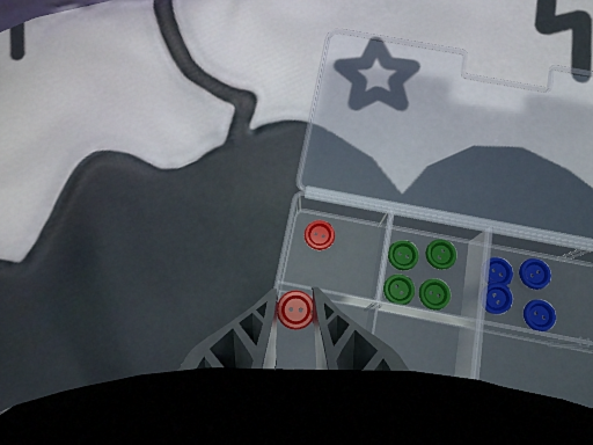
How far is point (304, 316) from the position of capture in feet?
0.482

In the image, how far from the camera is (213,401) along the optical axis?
19 mm

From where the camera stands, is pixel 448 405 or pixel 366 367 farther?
pixel 366 367

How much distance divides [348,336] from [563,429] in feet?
0.318

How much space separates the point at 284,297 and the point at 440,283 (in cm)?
6.3

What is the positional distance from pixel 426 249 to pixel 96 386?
0.175 metres

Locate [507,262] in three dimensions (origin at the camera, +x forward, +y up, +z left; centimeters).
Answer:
(18.1, -1.4, -7.6)

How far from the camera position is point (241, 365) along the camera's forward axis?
0.115m

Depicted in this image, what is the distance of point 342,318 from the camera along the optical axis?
0.406ft

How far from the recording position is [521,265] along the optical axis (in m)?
0.181

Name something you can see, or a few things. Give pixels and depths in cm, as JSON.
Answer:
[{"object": "green button", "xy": [399, 260], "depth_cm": 18.2}, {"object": "red button", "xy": [286, 316], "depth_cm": 14.7}, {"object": "blue button", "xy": [541, 281], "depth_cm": 18.0}]

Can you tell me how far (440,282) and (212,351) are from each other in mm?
99

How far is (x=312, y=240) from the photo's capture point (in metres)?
0.184

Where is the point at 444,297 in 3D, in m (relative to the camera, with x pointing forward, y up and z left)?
(0.179, -0.026, -0.052)

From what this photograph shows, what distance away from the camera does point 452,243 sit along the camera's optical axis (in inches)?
7.22

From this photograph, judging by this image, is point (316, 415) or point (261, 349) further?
point (261, 349)

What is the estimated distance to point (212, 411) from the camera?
0.019 m

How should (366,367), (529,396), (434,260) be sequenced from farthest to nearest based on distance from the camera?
1. (434,260)
2. (366,367)
3. (529,396)
